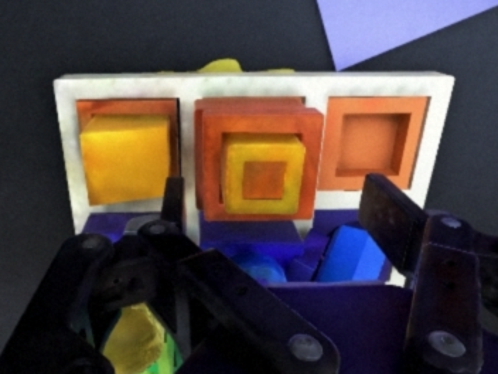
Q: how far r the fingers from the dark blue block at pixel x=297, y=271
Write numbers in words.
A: sixty-one millimetres
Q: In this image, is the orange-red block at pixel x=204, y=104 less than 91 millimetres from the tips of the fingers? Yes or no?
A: yes
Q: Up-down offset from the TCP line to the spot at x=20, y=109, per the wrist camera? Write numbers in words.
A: fifteen millimetres up
